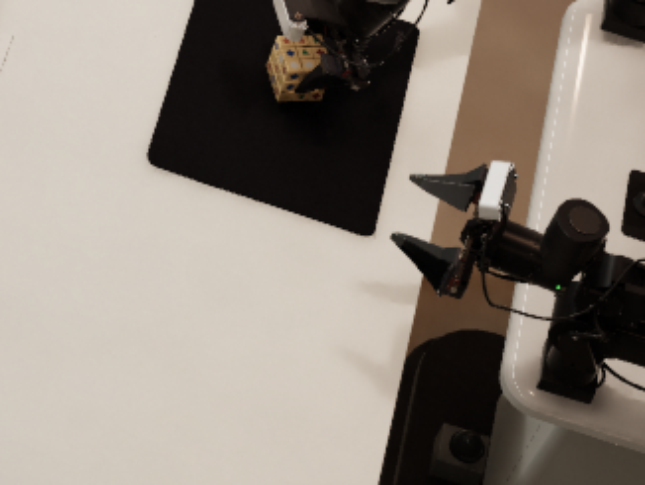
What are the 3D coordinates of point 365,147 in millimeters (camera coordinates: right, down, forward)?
(52, -115, 3390)

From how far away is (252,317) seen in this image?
3.190 metres

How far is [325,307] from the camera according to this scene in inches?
127.08

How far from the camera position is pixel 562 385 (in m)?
3.227

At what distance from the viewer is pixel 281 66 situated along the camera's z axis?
3.357 meters

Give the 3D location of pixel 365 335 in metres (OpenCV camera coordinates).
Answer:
(0.049, 0.107, 3.219)

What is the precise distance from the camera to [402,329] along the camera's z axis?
10.628 ft

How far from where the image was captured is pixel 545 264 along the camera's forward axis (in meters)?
3.090

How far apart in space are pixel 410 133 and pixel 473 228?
1.154 feet

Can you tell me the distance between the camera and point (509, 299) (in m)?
4.312

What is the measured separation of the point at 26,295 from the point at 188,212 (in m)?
0.241

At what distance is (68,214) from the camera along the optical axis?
320.8 cm

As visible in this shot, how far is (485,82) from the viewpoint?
4584 mm

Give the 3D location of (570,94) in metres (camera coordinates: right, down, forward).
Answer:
(0.317, -0.190, 3.561)
